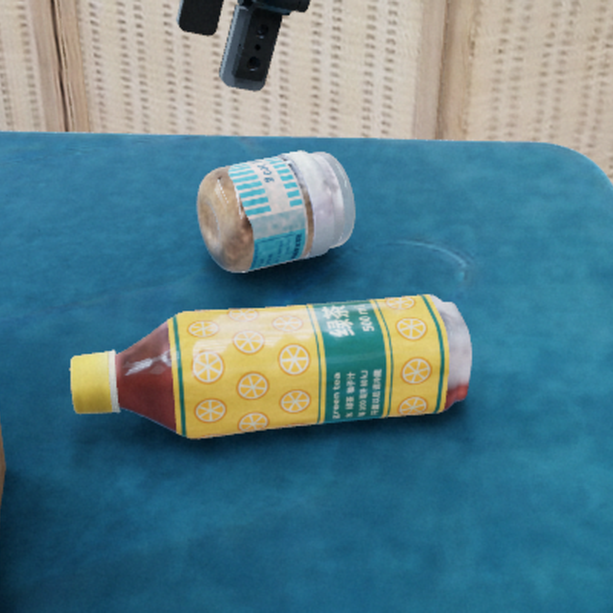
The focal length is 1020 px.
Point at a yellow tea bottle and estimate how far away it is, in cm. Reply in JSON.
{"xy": [207, 368], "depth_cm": 49.9}
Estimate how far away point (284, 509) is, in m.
0.491
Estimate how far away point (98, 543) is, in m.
0.469
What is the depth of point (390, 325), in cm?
52.3
